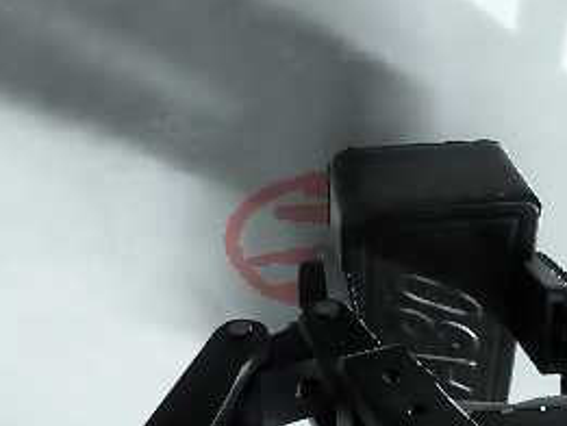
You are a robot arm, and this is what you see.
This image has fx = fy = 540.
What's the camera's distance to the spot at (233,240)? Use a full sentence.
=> The camera is separated from the spot at (233,240) by 7.9 inches.
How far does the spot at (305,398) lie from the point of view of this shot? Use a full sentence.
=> The spot at (305,398) has a depth from the camera of 4.7 inches.
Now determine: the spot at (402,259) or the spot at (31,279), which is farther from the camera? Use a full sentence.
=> Of the two, the spot at (402,259) and the spot at (31,279), the farther is the spot at (31,279).
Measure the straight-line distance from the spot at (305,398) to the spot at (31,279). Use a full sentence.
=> Going straight from the spot at (305,398) to the spot at (31,279) covers 5.4 inches.
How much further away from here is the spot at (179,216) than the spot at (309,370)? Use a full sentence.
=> Taking the spot at (309,370) as the reference, the spot at (179,216) is farther away by 3.1 inches.
